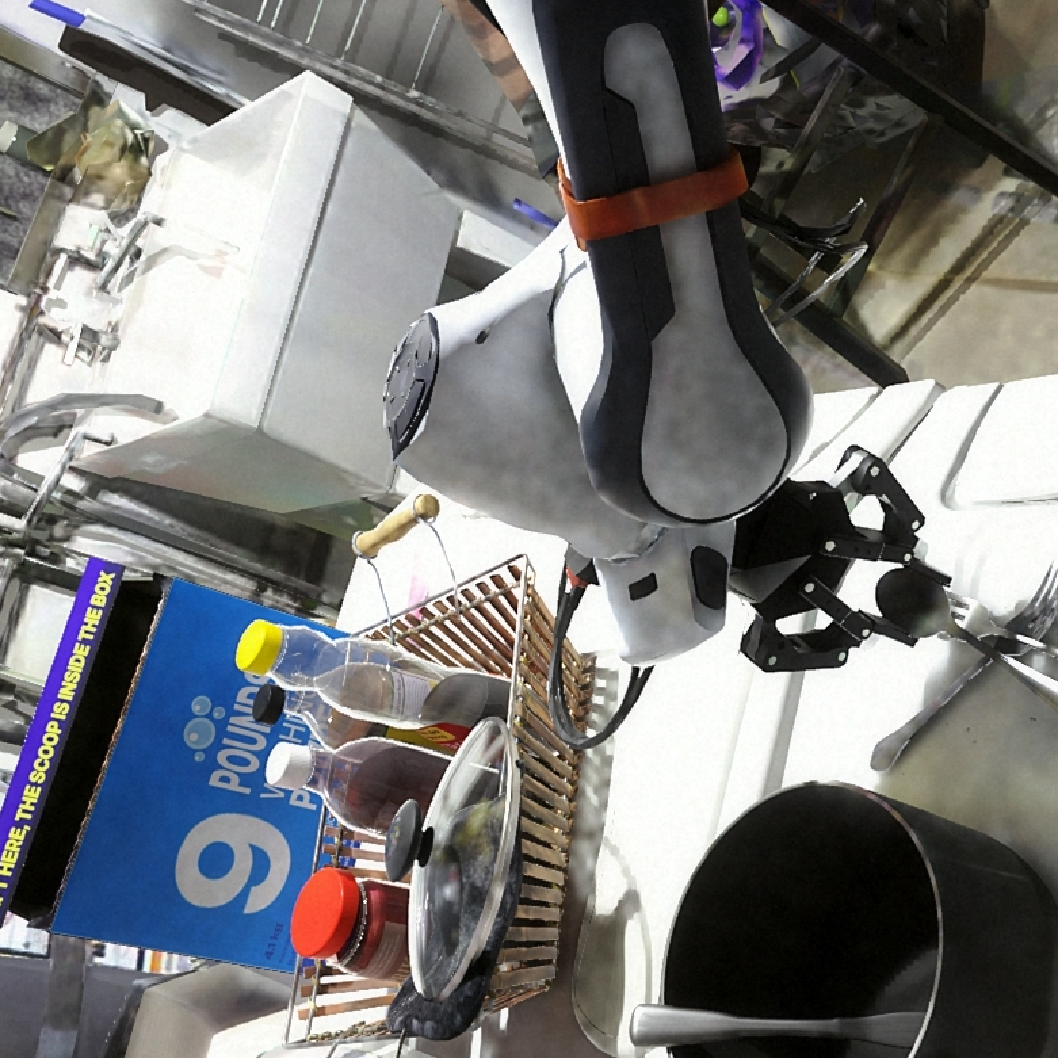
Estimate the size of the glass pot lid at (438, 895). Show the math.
True size: about 17.4 cm
Endpoints: (419, 992), (472, 730)
Size in the image = sqrt((472 - 419)^2 + (992 - 730)^2) = 267 px
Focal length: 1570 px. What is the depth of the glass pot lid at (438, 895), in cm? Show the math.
Distance = focal length * true size / size in the image = 1570 * 17.4 / 267 = 102.3 cm
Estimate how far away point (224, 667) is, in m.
1.286
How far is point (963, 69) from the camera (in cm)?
266.0
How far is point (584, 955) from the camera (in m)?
1.064
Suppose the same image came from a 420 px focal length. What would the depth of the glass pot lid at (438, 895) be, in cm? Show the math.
Distance = focal length * true size / size in the image = 420 * 17.4 / 267 = 27.4 cm
